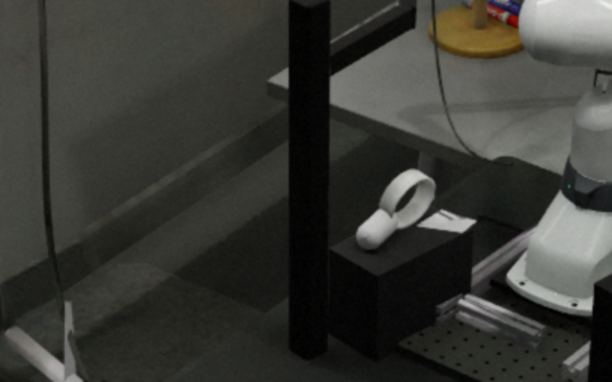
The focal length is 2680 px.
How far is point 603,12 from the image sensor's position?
3.284 meters

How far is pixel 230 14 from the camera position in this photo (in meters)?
4.980

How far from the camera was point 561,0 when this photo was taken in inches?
129.75

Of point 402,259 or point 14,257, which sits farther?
point 14,257

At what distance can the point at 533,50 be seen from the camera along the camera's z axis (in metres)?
3.319

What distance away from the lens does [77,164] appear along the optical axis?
473.7 centimetres

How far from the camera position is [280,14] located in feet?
16.788

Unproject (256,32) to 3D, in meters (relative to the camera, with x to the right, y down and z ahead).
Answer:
(-0.094, -0.301, 5.069)

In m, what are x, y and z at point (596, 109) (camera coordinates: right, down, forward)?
(0.365, -0.103, 3.362)

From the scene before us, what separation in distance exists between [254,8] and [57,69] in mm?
562

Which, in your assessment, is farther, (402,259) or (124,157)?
(124,157)

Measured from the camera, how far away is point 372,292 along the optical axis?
3317 mm

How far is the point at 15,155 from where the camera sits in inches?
180.49

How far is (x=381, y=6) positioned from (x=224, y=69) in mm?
514

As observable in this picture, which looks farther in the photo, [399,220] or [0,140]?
[0,140]

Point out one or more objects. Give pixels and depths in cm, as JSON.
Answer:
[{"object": "wooden peg stand", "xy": [454, 32], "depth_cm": 423.6}, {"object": "white ring", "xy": [372, 232], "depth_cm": 332.8}]

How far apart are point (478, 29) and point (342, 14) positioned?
3.537 feet

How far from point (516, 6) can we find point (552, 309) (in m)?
0.975
